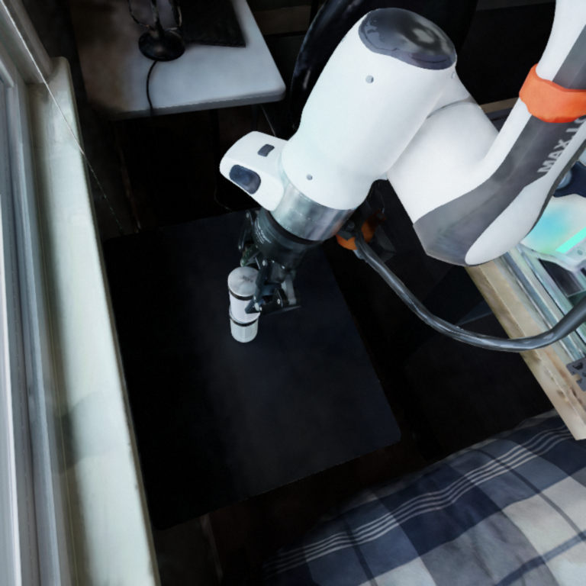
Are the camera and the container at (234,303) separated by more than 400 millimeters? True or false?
true

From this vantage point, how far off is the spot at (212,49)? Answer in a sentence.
The range from the camera to the spot at (212,49) is 906 millimeters.

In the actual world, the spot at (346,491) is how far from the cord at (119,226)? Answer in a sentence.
Taking depth into account, the spot at (346,491) and the cord at (119,226) are 977 millimeters apart.

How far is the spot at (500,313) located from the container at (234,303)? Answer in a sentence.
The actual distance between the spot at (500,313) and the container at (234,303) is close to 422 millimeters.

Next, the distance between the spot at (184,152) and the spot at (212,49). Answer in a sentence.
The distance of the spot at (184,152) from the spot at (212,49) is about 872 millimeters.

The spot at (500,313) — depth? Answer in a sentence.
Looking through the camera, the spot at (500,313) is about 629 millimeters away.

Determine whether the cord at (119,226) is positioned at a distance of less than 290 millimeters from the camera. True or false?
false

